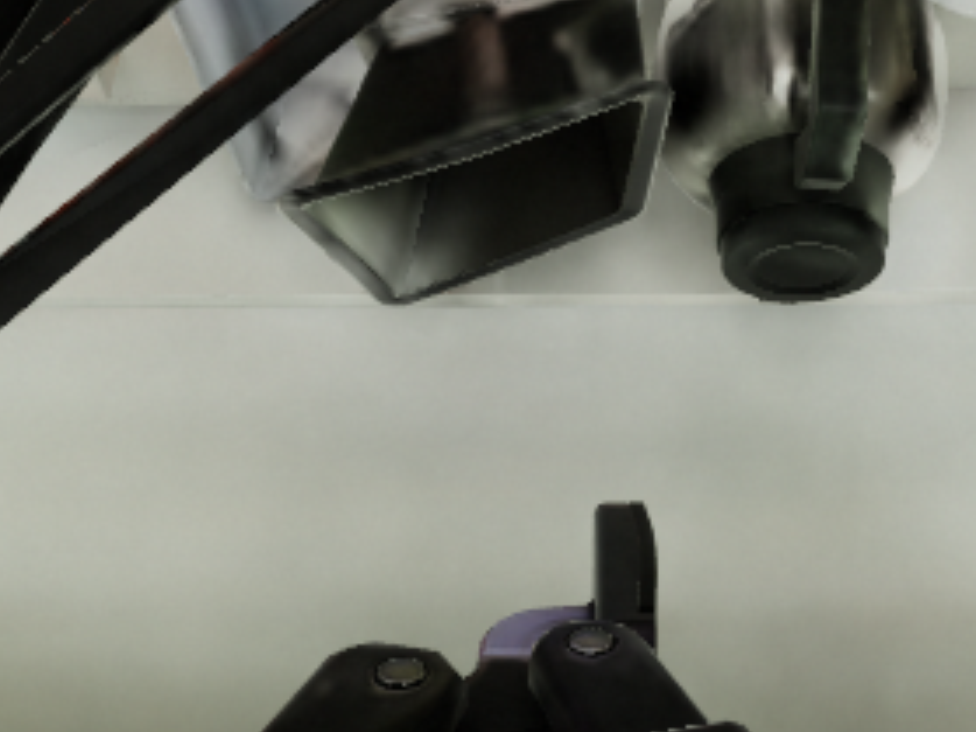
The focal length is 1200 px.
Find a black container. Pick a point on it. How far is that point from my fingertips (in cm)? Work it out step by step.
Where the fingertips would meet: pixel (820, 562), depth: about 17.0 cm
Black container: pixel (512, 134), depth: about 56.9 cm
Ahead = object depth - fingertip depth = 56.9 - 17.0 = 39.9 cm
Right of the fingertips: about -7.3 cm
Down from the fingertips: about -13.0 cm
Distance = sqrt(ahead^2 + right^2 + down^2) = sqrt(39.9^2 + (-7.3)^2 + (-13.0)^2) = 42.6 cm
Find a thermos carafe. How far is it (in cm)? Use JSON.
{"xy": [781, 8], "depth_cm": 61.2}
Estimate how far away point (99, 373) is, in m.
0.786
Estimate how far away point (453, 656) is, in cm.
69.3
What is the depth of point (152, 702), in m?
0.699
